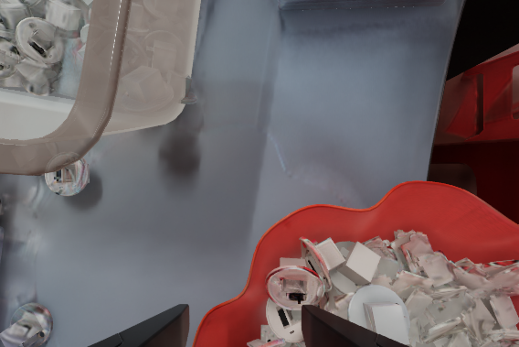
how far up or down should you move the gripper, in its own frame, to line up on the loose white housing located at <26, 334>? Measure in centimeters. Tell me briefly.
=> Move the gripper 6.9 cm down.
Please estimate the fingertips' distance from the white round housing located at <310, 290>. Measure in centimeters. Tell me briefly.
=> That's about 5.9 cm.
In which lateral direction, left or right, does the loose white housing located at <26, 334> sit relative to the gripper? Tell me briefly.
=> Looks like left.
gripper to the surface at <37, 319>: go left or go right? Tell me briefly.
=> For the surface at <37, 319>, it's left.
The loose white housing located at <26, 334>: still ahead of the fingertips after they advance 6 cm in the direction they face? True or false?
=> True
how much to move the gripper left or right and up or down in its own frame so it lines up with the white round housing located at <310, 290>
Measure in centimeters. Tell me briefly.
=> Move 3.7 cm to the right and 1.5 cm down.
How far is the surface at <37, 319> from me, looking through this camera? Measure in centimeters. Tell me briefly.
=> Close to 20.5 cm.
